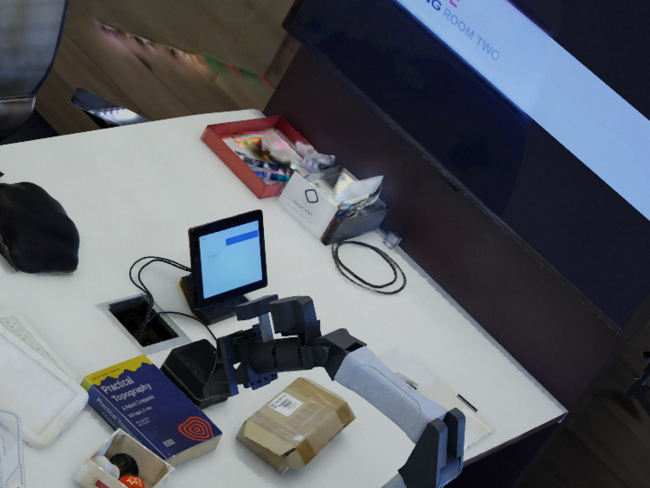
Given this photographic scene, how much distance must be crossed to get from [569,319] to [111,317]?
1.204 metres

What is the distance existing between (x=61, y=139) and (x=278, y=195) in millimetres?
601

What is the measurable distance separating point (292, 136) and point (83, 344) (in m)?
1.271

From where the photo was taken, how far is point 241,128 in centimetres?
456.6

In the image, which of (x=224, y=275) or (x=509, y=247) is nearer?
(x=224, y=275)

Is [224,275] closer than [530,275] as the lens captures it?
Yes

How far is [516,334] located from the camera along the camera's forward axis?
4.359 m

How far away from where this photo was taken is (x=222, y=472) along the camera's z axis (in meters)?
3.453

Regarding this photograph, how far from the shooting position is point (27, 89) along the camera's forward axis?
444.3cm

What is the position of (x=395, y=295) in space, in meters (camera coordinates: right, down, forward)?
(0.175, 0.128, 4.323)

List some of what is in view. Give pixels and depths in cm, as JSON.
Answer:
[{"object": "brown cardboard box", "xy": [267, 432], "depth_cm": 352.4}, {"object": "red tray", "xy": [239, 127], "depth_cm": 455.2}, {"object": "white cardboard", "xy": [309, 205], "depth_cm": 434.2}, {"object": "black tablet", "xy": [214, 245], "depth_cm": 379.2}]

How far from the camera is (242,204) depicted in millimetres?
4304

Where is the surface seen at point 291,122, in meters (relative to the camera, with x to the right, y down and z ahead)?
(-0.091, -0.326, 4.682)

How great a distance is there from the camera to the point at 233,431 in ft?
11.723

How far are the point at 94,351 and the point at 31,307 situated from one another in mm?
159

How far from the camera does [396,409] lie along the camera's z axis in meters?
2.780

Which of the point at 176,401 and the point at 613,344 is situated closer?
the point at 176,401

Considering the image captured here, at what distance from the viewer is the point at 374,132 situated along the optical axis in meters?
4.527
